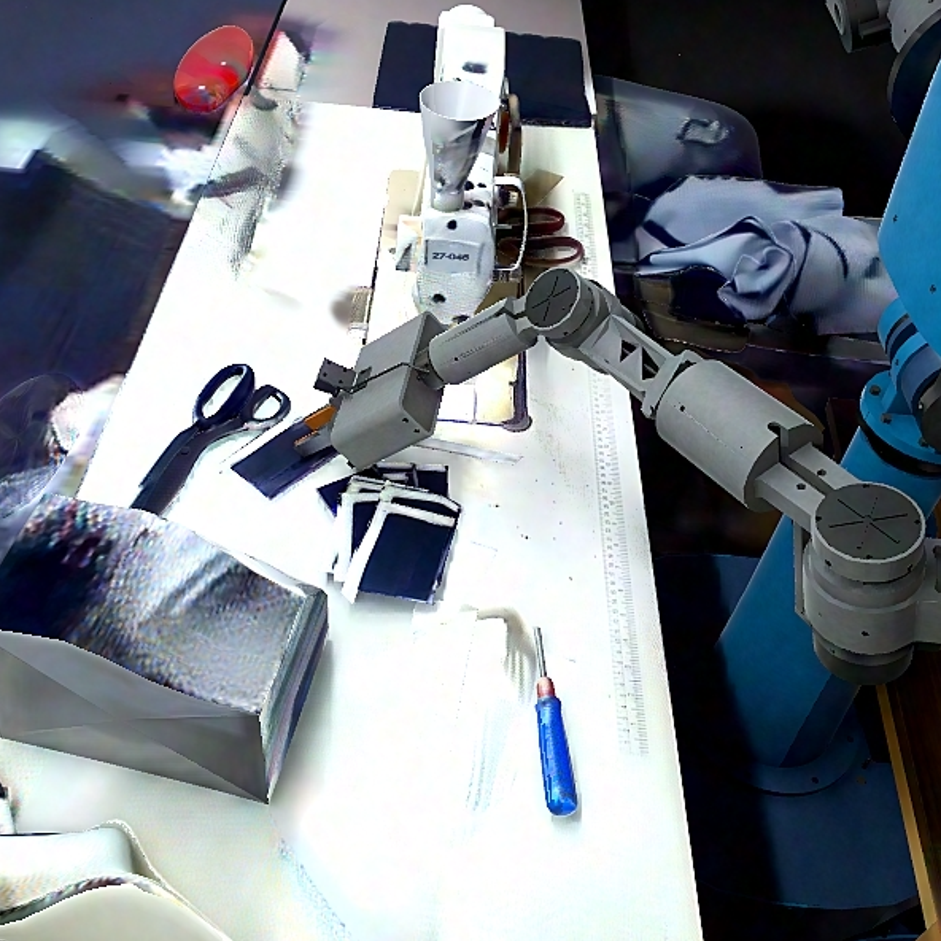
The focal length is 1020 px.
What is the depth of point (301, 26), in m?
1.736
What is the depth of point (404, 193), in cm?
136.3
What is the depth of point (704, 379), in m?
0.725
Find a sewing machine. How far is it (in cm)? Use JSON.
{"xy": [463, 170], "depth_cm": 90.7}
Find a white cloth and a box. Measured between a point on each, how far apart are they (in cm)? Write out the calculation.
White cloth: at (123, 894), depth ≈ 61.6 cm
Box: at (96, 633), depth ≈ 66.8 cm
Offset across the image ≈ 14.7 cm
Depth offset = 66.8 - 61.6 = 5.2 cm
Total distance = √(offset across the image² + depth offset²) = √(14.7² + 5.2²) = 15.6 cm
